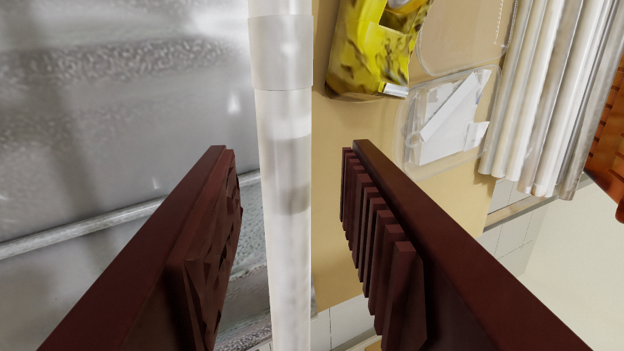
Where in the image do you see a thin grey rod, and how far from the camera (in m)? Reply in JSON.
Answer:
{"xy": [92, 225], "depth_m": 0.196}

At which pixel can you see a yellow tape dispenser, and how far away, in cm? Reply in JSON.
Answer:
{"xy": [396, 17], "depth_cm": 25.3}

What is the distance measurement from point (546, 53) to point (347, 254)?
0.977ft

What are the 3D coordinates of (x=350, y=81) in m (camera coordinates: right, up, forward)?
(0.027, 0.072, 0.242)

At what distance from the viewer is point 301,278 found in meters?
0.100

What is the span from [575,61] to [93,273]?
48.5 cm

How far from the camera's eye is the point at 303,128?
0.262 ft

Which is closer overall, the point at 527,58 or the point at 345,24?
the point at 345,24

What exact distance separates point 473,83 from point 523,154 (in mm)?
122

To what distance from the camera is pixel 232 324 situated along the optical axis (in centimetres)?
30.5

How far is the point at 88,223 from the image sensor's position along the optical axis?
7.69 inches

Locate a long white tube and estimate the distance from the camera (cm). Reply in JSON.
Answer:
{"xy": [276, 66], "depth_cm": 7.1}

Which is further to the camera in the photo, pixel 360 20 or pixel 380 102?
pixel 380 102

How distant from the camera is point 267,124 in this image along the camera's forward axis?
0.256ft

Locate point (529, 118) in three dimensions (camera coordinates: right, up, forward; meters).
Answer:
(0.242, 0.063, 0.371)

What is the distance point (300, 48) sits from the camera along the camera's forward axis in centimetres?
7.1

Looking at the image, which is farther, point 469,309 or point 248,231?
point 248,231

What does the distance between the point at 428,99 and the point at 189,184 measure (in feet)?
0.983

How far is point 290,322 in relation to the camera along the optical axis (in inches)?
4.17

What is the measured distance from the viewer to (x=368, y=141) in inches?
2.96
